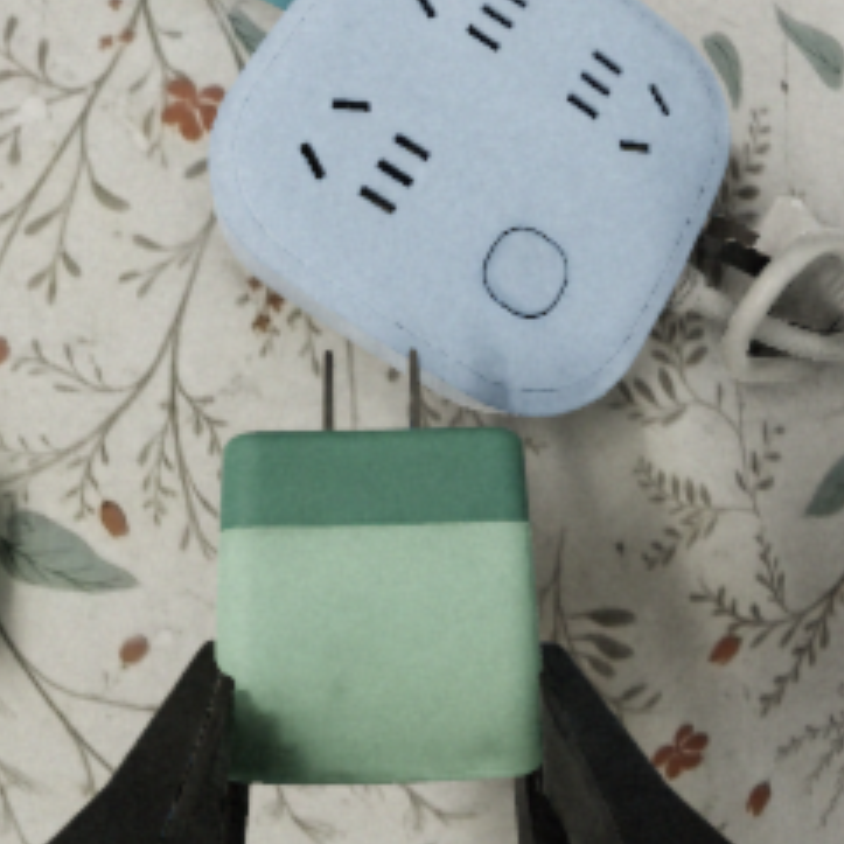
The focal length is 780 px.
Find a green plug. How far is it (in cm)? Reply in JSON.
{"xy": [379, 656], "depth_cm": 8.6}
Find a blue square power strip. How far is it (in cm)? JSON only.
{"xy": [576, 141], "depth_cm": 15.3}
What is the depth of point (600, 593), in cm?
18.0
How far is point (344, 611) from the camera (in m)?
0.089
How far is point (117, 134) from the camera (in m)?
0.170
